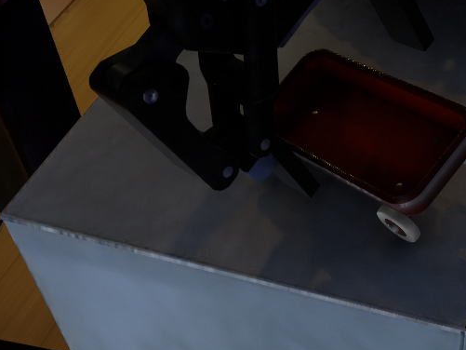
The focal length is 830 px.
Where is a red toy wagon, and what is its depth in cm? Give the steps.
Location: (419, 129)
Edge pixels: (335, 177), (409, 83)
Span in the image = sqrt((409 - 335)^2 + (177 - 83)^2) = 120 px
Physical span ≈ 5.1 cm
Distance = focal length * physical span / span in the image = 830 * 5.1 / 120 = 35.3 cm
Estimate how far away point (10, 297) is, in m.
1.350
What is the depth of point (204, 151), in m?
0.295
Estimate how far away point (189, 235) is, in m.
0.370
